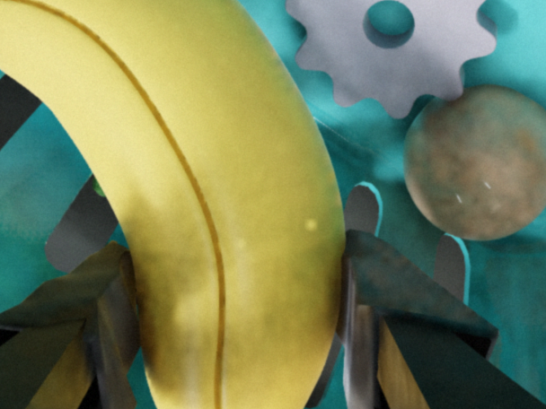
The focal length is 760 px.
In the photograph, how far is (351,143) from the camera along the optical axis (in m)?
0.228

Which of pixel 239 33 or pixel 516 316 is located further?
pixel 516 316

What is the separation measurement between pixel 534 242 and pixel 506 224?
0.037 meters

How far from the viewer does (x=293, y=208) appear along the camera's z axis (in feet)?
0.349

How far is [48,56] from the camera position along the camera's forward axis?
0.348ft

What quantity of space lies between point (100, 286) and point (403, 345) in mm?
43

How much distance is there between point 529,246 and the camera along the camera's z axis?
230 millimetres

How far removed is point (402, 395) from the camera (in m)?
0.088

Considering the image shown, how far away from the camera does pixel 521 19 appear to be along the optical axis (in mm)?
196

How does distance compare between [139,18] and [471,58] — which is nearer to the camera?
[139,18]

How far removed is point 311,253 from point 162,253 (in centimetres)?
2.1

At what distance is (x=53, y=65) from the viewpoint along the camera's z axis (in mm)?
106

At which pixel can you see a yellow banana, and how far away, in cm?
(108, 69), 10.3 cm

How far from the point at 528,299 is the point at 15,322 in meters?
0.162

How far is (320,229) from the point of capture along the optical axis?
110 millimetres

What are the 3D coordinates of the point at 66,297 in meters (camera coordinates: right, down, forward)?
(-0.028, 0.013, 0.103)

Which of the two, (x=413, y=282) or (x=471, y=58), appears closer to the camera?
(x=413, y=282)

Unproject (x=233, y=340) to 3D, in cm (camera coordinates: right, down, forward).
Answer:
(-0.6, 1.9, 10.7)
